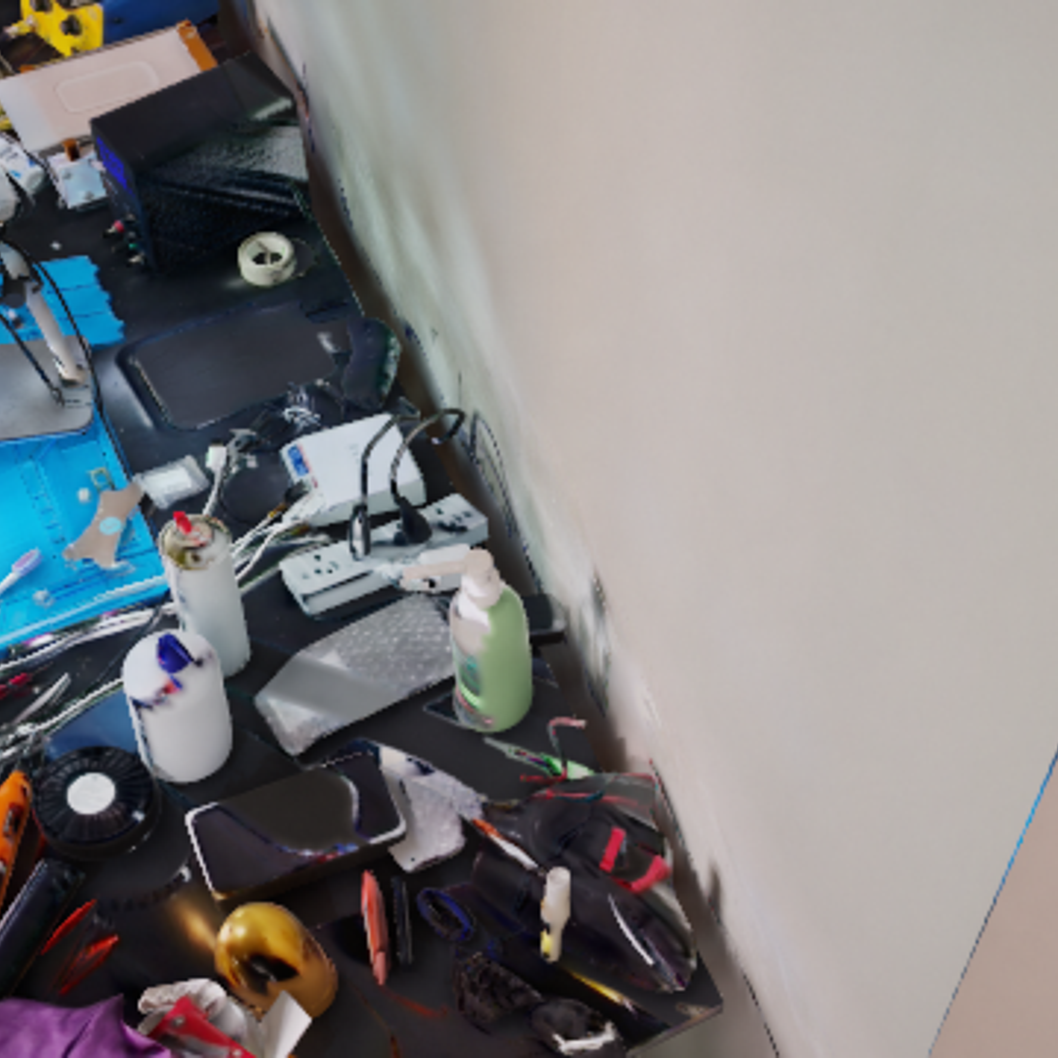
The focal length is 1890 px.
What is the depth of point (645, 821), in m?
1.532
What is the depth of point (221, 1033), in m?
1.360
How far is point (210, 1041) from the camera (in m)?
1.356
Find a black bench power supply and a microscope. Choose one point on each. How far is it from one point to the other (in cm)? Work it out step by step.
Black bench power supply: at (227, 180), depth ≈ 185.6 cm
Microscope: at (19, 377), depth ≈ 174.2 cm
Offset in the image plane ≈ 25.9 cm
Depth offset = 185.6 − 174.2 = 11.4 cm
Total distance = √(offset in the image plane² + depth offset²) = √(25.9² + 11.4²) = 28.3 cm
